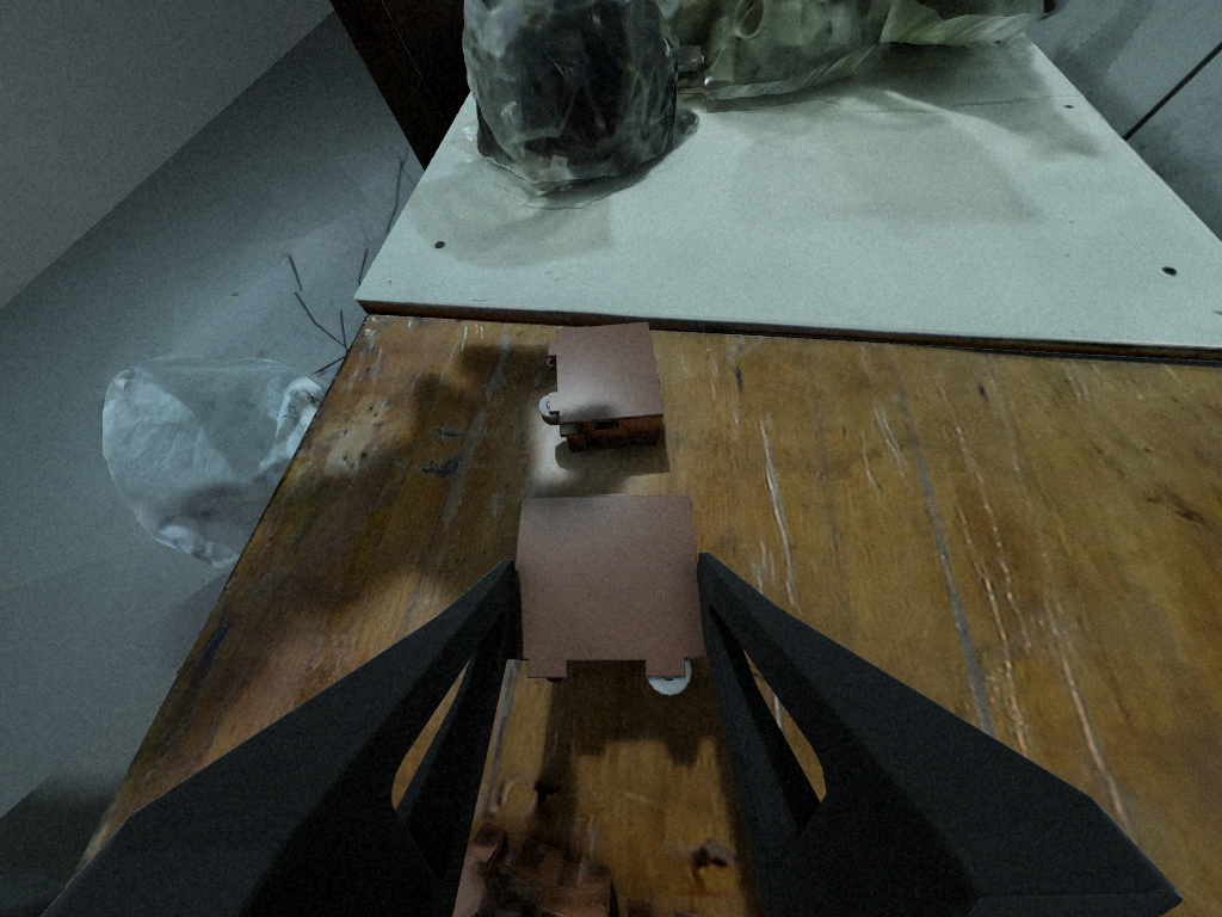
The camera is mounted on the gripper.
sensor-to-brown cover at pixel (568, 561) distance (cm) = 11.2
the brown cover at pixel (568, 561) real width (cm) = 5.6
